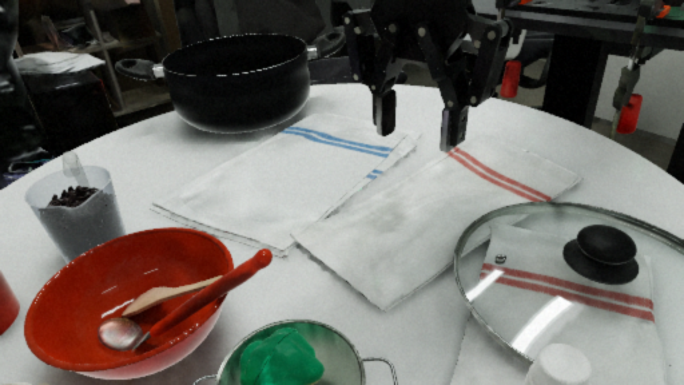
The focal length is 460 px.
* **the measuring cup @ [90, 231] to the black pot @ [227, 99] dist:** 30.5 centimeters.
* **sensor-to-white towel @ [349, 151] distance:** 67.2 centimeters.
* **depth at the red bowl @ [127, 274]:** 44.3 centimeters.
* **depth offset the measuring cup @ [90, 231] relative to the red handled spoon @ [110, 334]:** 6.3 centimeters.
